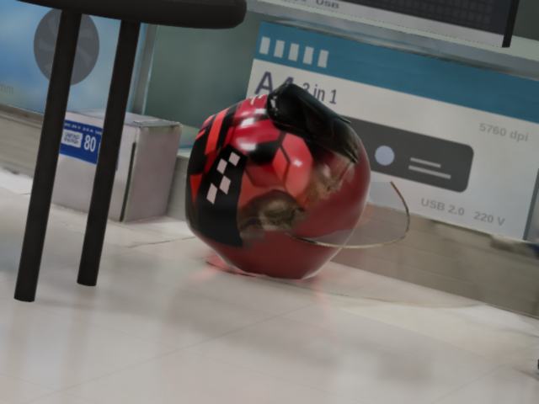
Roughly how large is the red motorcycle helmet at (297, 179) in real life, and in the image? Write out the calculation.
Real size ≈ 27.6 cm
Edges: (187, 225), (366, 152)
Size in the image = sqrt((366 - 187)^2 + (225 - 152)^2) = 193 px
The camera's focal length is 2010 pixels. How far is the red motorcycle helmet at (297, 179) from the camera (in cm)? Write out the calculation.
Distance = focal length * real size / size in the image = 2010 * 27.6 / 193 = 287.4 cm
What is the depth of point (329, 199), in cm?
280.3
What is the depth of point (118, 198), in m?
3.048
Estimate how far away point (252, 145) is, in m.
2.819
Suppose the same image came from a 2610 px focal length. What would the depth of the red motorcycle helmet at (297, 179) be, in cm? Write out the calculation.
Distance = focal length * real size / size in the image = 2610 * 27.6 / 193 = 373.2 cm
